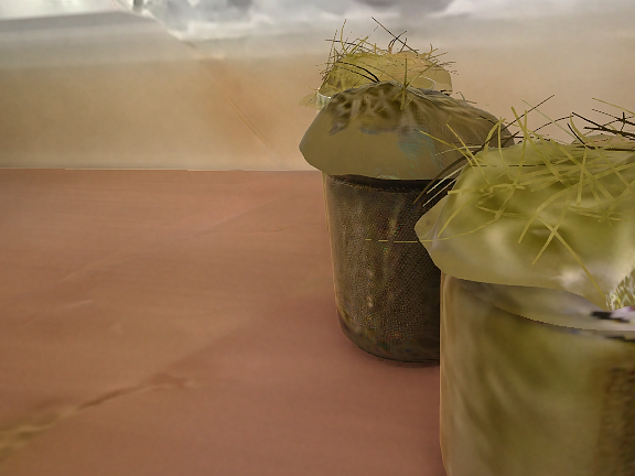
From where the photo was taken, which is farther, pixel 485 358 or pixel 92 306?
pixel 92 306

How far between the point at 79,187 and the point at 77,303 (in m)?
0.253

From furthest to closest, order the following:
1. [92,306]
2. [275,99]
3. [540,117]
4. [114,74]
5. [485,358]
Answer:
1. [114,74]
2. [275,99]
3. [540,117]
4. [92,306]
5. [485,358]

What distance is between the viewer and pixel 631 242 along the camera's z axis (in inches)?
5.20

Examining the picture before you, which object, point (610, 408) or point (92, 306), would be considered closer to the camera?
point (610, 408)

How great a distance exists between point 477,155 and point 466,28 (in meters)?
0.397

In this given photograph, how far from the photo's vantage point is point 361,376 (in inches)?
11.09

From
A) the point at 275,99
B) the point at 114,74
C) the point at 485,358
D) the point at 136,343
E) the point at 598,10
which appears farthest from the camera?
the point at 114,74

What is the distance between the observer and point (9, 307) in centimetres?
37.9

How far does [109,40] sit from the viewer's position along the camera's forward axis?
0.620 metres

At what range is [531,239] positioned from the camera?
0.467ft

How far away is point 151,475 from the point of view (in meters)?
0.239

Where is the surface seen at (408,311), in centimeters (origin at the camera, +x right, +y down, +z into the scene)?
(4.4, 3.6, 26.6)

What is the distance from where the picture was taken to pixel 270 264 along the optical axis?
0.398m

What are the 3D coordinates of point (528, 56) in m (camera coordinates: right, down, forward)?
(0.196, -0.168, 0.503)

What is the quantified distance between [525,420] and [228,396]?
6.25 inches

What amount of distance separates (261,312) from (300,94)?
1.018 feet

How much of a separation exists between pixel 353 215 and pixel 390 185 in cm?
2.5

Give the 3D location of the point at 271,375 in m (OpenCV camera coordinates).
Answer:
(-0.024, 0.072, 0.289)

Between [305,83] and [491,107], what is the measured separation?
0.190 metres

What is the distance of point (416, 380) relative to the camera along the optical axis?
0.275 m

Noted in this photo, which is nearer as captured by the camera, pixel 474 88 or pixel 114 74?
pixel 474 88

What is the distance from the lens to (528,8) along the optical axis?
48.7 centimetres
